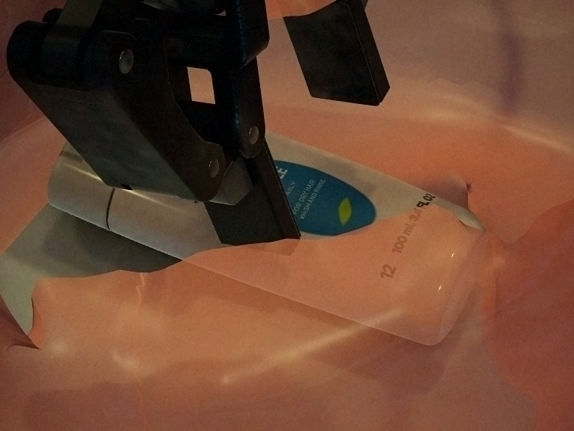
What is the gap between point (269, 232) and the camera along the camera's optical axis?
1.836ft

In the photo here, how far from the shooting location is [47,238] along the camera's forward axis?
0.64m

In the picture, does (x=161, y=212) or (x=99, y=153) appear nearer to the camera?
(x=99, y=153)

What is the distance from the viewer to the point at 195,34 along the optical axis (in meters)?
0.52

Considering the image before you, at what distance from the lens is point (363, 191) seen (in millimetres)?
609

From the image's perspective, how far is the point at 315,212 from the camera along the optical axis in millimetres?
605

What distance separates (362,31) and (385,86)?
0.02 metres

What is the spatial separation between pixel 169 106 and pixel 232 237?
7.8 centimetres

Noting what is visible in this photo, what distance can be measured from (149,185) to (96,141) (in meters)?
0.02

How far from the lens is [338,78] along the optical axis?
59.2cm

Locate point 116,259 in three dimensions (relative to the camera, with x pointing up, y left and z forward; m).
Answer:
(-0.012, 0.048, 0.633)

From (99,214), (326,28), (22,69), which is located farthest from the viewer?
(99,214)

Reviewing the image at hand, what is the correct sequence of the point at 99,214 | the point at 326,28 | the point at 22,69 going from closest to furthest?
the point at 22,69 → the point at 326,28 → the point at 99,214

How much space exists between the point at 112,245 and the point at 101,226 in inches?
0.49

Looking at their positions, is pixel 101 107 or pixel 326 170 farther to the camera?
pixel 326 170

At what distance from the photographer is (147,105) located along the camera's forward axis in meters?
0.49

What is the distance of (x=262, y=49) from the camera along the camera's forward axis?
0.52 m

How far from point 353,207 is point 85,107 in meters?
0.13

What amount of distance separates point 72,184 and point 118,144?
12.2cm

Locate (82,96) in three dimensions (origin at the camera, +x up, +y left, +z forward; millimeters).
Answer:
(26, 44, 484)

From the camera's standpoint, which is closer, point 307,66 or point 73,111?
point 73,111

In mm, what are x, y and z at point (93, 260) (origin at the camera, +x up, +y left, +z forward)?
(-13, 55, 633)

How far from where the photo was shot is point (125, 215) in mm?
616
